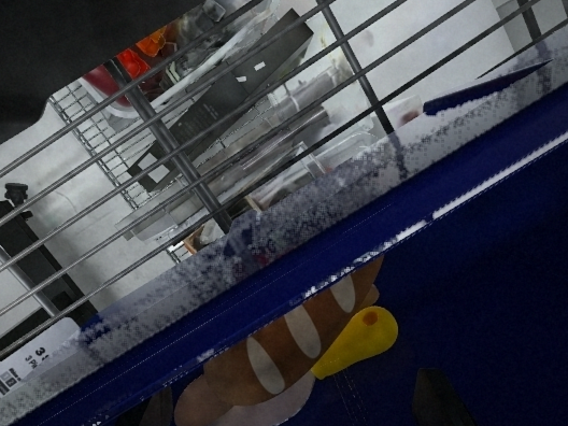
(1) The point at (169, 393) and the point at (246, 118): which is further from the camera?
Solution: point at (246, 118)
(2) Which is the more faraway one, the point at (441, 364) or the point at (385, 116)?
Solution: point at (385, 116)
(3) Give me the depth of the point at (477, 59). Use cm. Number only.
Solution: 92.1
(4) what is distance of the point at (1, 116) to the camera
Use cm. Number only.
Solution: 12.6
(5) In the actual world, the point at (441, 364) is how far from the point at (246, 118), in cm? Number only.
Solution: 82.0
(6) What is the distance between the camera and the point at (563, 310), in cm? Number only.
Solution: 14.3
